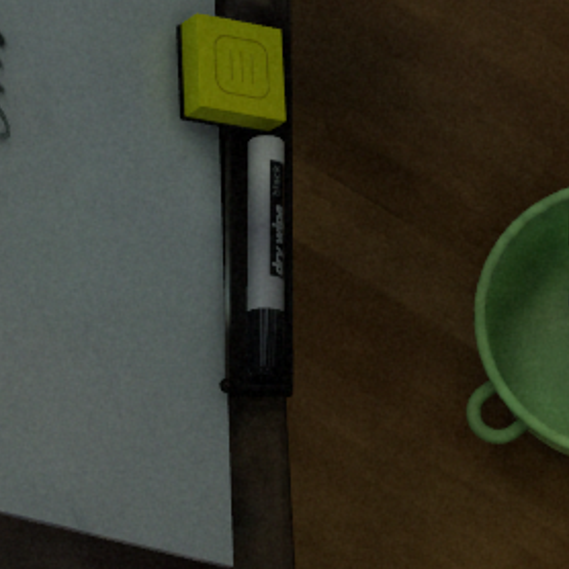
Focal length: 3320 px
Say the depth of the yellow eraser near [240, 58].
162 centimetres.

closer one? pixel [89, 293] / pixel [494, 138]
Pixel [89, 293].

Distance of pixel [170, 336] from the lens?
157 centimetres.

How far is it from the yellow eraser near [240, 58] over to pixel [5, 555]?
27 centimetres.

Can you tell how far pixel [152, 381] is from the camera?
156 centimetres.

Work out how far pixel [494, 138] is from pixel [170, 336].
35 centimetres.

